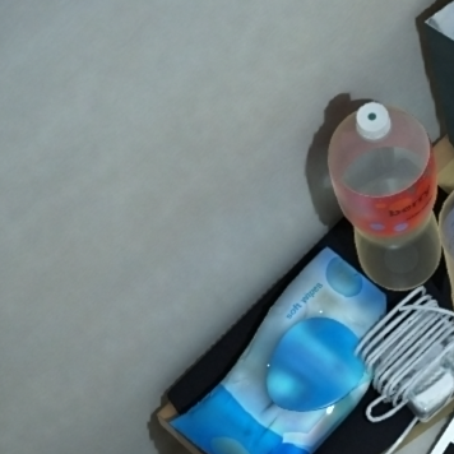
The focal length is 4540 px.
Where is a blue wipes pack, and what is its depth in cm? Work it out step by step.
Pixel: (323, 329)
Opposite edges: (253, 339), (347, 415)
Apparent span = √((347 − 253)² + (415 − 339)²) = 121 px
True span ≈ 11.6 cm
Depth = focal length × true span ÷ apparent span = 4540 × 11.6 ÷ 121 = 435.2 cm
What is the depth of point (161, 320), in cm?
423.3
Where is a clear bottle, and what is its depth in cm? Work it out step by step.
Pixel: (381, 195)
Opposite edges: (340, 207), (437, 185)
Apparent span = √((437 − 340)² + (207 − 185)²) = 99 px
True span ≈ 9.2 cm
Depth = focal length × true span ÷ apparent span = 4540 × 9.2 ÷ 99 = 421.9 cm
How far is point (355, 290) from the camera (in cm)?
434.1
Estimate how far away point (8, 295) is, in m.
3.937
